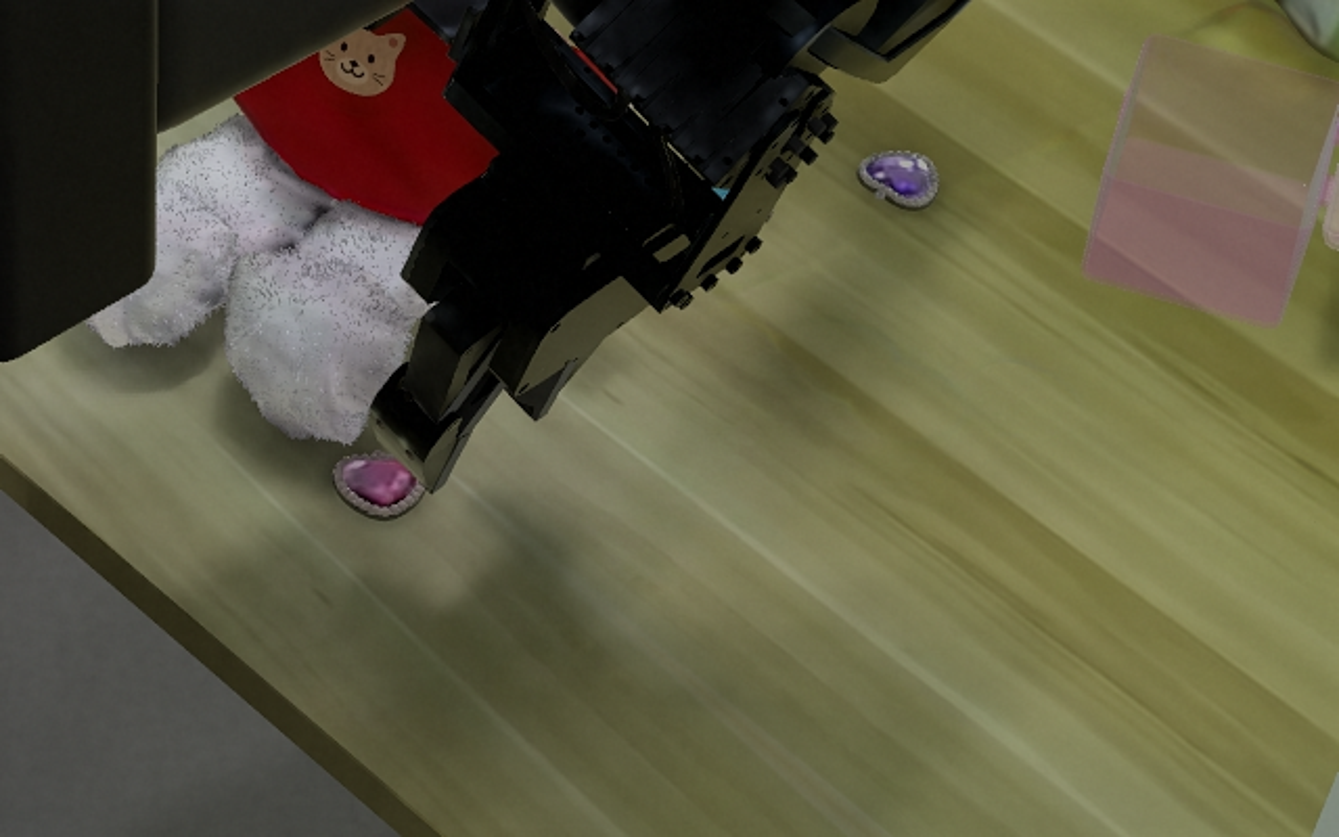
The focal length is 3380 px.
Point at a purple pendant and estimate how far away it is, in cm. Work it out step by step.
Pixel: (909, 193)
Opposite edges: (864, 160), (937, 193)
Apparent span = sqrt((937 - 864)^2 + (193 - 160)^2) = 80 px
True span ≈ 3.3 cm
Depth = focal length * true span / apparent span = 3380 * 3.3 / 80 = 139.4 cm
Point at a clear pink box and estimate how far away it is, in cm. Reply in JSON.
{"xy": [1260, 185], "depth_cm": 136.7}
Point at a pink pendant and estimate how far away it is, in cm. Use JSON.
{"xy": [379, 501], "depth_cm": 118.4}
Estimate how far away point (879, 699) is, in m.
1.149
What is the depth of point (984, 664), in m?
1.166
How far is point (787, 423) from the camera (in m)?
1.241
